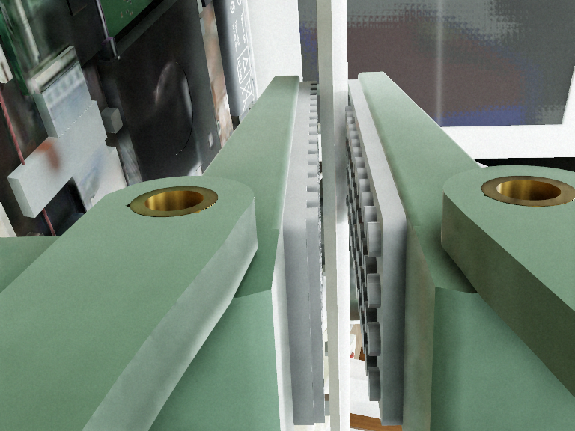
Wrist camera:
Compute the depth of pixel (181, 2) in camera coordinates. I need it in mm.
268 mm
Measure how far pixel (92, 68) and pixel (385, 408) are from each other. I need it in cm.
19.3 cm
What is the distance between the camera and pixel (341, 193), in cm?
11.0 cm
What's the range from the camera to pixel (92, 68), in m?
0.225 m
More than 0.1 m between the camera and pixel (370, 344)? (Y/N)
N
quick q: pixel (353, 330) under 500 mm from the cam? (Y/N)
N
